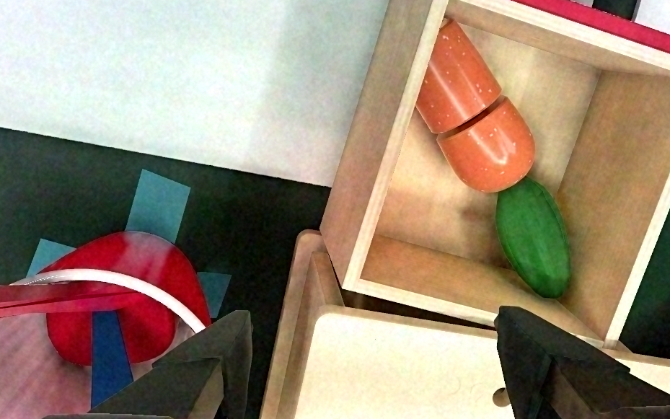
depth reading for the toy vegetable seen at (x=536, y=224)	342 millimeters.
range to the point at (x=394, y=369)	286 millimeters.
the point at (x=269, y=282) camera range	388 millimeters.
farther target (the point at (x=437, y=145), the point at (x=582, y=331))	The point at (x=437, y=145).
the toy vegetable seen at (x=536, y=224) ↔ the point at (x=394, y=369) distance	101 millimeters.
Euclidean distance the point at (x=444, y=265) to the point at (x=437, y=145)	58 millimeters.
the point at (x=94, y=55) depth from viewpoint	347 millimeters.
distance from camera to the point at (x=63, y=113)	352 millimeters.
